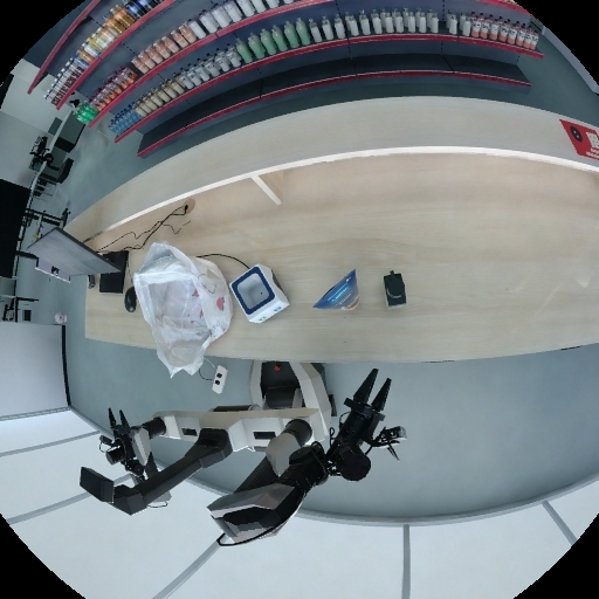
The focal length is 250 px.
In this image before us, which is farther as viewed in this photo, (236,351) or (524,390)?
(524,390)

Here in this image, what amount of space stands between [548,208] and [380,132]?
520 mm

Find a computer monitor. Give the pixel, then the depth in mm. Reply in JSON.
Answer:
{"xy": [67, 245], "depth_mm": 545}

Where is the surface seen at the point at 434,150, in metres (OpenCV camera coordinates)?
(0.258, -0.284, 0.377)

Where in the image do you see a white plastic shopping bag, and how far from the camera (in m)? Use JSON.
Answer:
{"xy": [183, 303], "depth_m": 0.730}

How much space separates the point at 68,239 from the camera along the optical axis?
0.51 metres

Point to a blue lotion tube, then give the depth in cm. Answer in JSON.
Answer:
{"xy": [344, 298], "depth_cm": 44.6}

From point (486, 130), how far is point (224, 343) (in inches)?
32.21

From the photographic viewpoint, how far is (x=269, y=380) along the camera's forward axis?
153.0cm

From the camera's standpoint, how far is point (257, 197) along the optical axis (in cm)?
68.1

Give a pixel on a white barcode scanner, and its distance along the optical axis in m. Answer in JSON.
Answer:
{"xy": [270, 298], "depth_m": 0.575}

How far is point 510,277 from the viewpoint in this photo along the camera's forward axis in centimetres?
45.4

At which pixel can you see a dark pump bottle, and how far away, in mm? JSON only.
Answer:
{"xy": [396, 288], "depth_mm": 417}

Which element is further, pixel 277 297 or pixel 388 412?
pixel 388 412

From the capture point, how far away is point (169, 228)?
78.9cm

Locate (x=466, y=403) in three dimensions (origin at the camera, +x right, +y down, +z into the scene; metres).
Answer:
(1.051, 0.653, 1.266)

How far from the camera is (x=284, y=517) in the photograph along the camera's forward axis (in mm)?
292

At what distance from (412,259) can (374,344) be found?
0.21 meters

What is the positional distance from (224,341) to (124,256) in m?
0.60

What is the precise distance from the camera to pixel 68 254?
0.61m

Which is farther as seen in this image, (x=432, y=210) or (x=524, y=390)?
(x=524, y=390)

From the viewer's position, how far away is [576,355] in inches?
38.91
